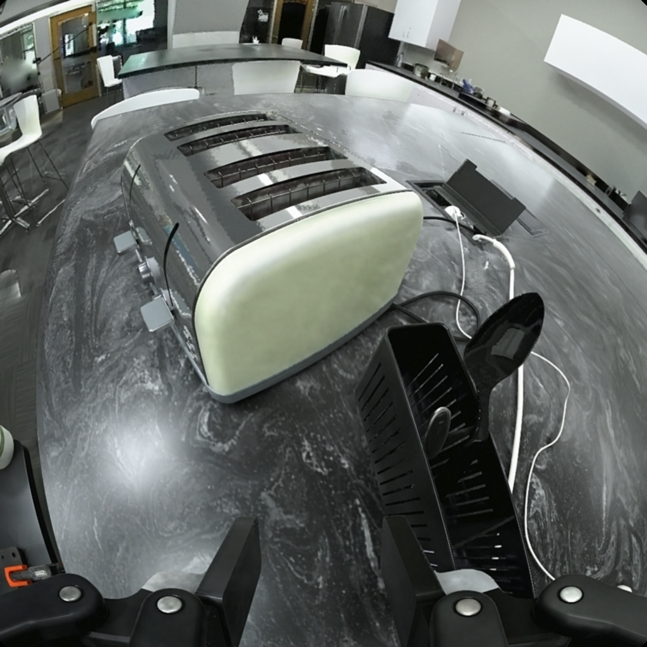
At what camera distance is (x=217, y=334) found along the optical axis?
7.81 inches

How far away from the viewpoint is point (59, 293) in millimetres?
326

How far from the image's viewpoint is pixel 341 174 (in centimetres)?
25.4

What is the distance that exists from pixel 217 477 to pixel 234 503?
2.9 cm

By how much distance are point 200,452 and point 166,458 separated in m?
0.04

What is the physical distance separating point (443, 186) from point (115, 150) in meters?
0.83

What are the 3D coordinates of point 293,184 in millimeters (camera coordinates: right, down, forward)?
(-24, -109, 229)

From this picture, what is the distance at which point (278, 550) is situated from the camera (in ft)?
0.72

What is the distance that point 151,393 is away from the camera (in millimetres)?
282

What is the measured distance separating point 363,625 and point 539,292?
0.58 m

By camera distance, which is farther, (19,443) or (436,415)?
(19,443)

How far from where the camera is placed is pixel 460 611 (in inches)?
1.30

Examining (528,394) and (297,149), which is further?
(528,394)

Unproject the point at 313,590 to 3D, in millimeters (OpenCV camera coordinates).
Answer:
(-9, 230, 200)

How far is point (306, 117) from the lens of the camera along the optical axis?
81.1cm

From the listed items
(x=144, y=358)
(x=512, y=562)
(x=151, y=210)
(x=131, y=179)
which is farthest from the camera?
(x=144, y=358)

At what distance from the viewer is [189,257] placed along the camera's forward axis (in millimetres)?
185
